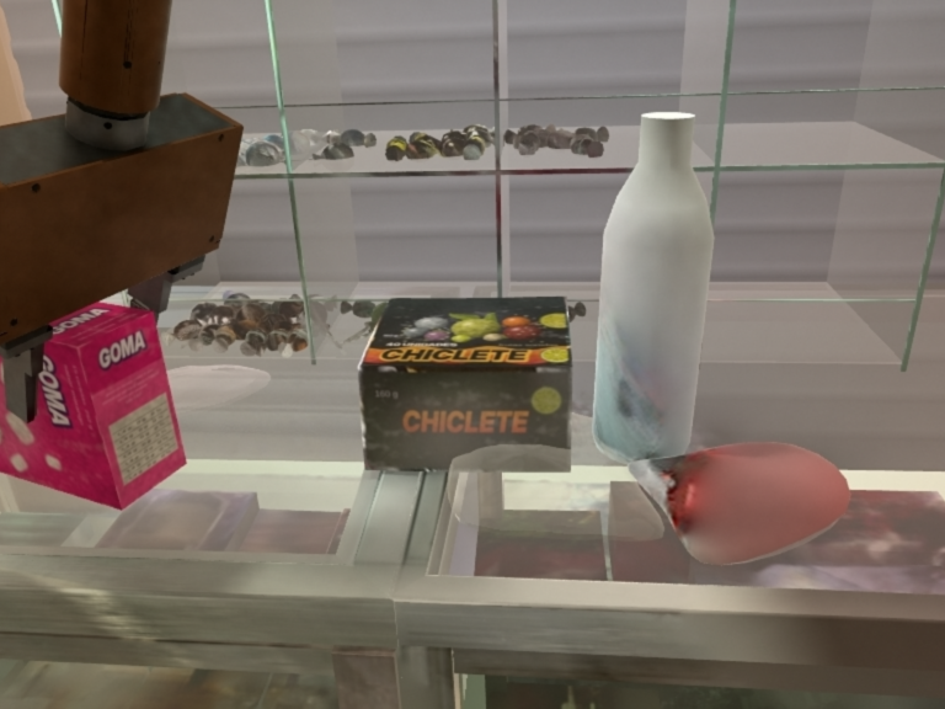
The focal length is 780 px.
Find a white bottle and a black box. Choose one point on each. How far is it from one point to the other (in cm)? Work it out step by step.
White bottle: pixel (641, 415), depth ~ 45.9 cm
Black box: pixel (465, 361), depth ~ 46.0 cm
Difference across the image ~ 10.8 cm
Depth difference = 46.0 - 45.9 = 0.1 cm
Total distance = sqrt(difference across the image**2 + depth difference**2) = sqrt(10.8**2 + 0.1**2) = 10.8 cm
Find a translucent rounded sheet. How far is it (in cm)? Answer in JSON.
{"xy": [207, 390], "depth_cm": 57.8}
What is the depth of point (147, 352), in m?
0.460
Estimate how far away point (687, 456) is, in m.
0.464
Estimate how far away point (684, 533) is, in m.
0.404
